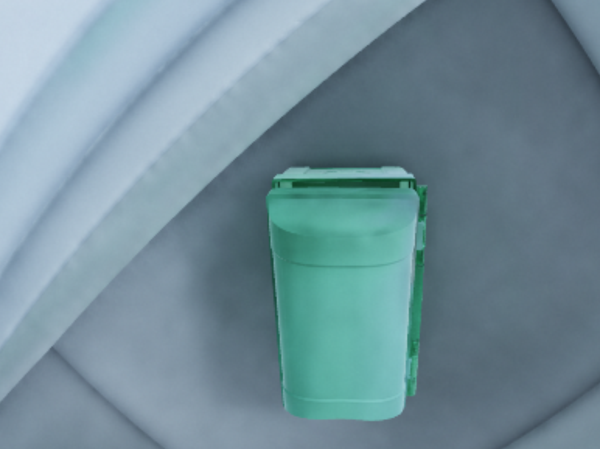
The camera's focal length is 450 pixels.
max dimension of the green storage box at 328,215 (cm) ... 13
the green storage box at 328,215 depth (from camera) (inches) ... 8
